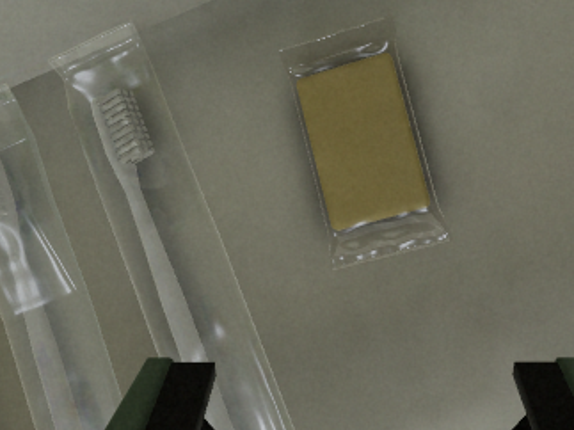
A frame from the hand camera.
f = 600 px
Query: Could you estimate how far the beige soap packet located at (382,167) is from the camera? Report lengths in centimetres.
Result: 19.4 centimeters
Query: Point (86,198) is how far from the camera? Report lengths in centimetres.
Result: 23.4 centimeters
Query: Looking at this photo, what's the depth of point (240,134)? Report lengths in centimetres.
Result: 21.8 centimeters
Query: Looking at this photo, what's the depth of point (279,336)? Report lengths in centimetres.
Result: 21.2 centimeters
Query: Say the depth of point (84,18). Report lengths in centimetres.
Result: 21.0 centimeters
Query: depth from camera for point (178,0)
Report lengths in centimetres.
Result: 21.6 centimeters
